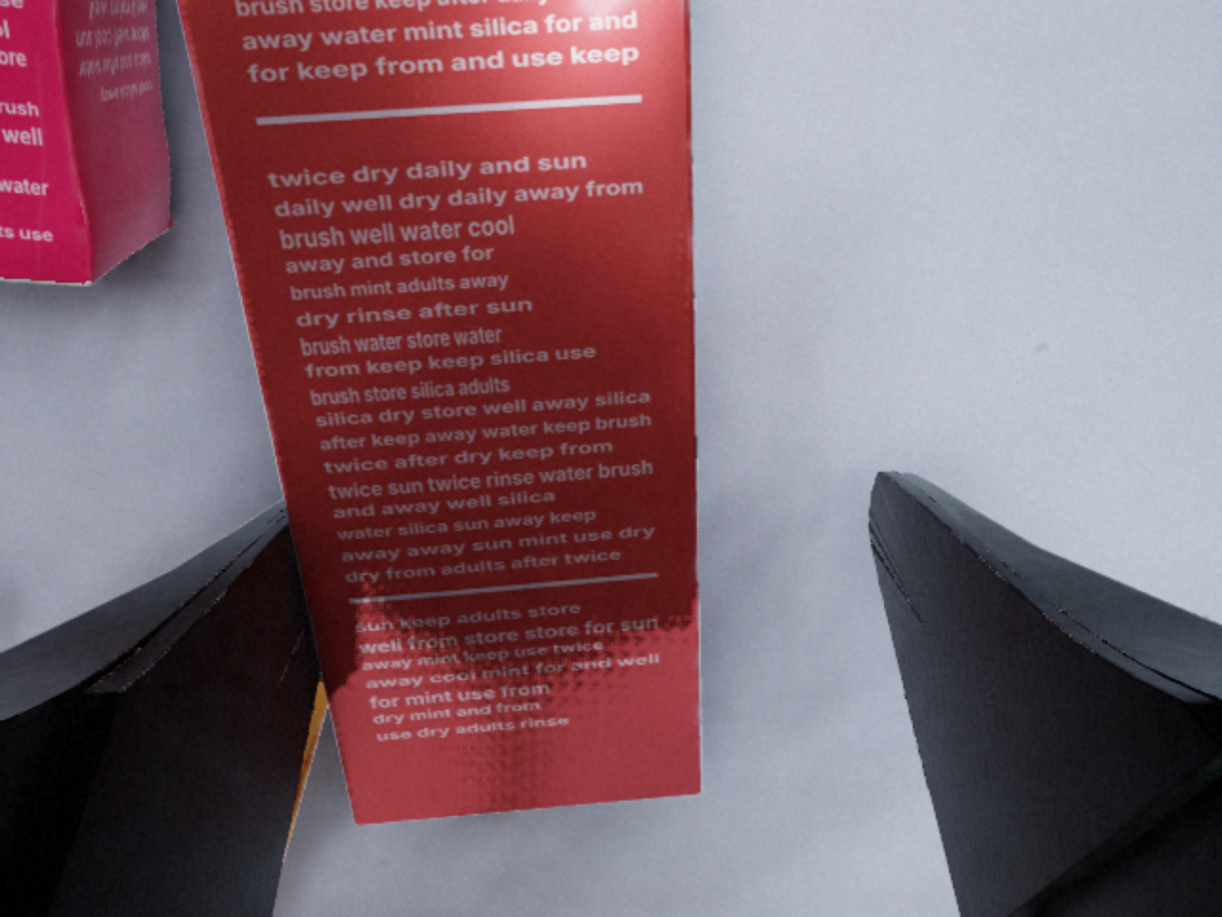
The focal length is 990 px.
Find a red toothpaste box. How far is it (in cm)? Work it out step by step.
Position in the image: (463, 453)
Edge pixels: (265, 412), (696, 406)
Size in pixels = √((696 - 265)² + (412 - 406)²) = 431 px
Physical size ≈ 5.3 cm
Distance = focal length · physical size / size in pixels = 990 · 5.3 / 431 = 12.2 cm
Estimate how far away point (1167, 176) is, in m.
0.15
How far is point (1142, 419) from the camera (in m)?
0.17
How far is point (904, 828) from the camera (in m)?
0.21
